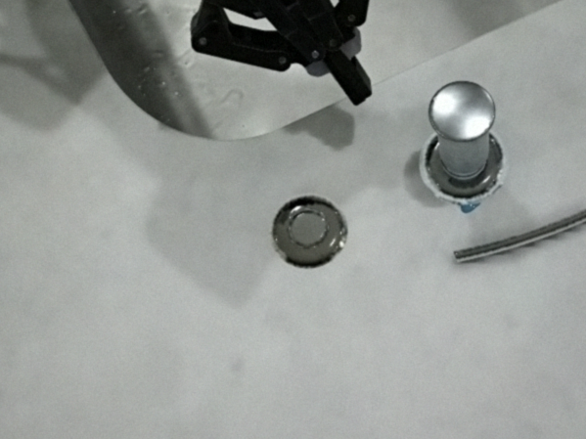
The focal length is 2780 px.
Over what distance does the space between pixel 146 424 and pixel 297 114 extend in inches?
14.85

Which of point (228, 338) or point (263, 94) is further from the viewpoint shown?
point (263, 94)

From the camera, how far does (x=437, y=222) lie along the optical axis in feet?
5.358

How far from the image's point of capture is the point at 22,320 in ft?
5.366

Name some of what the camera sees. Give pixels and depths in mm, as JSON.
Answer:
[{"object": "grey soap dispenser", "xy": [457, 118], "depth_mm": 1566}, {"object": "round metallic disc", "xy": [304, 223], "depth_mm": 1633}]

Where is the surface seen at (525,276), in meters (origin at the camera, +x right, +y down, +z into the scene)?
(0.136, 0.033, 1.617)

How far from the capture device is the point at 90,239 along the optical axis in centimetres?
164.9

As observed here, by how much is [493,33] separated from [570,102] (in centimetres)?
6.4

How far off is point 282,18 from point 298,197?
5.06 inches

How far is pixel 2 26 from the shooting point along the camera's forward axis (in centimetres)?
170.0

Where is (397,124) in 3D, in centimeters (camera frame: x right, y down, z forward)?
(6.2, -5.7, 165.6)

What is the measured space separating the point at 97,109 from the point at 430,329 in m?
0.245

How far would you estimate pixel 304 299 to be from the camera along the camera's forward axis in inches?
63.96

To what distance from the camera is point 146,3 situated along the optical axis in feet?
6.420

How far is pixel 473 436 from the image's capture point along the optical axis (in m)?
1.588

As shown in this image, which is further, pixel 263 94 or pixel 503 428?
pixel 263 94

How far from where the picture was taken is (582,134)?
5.392 feet
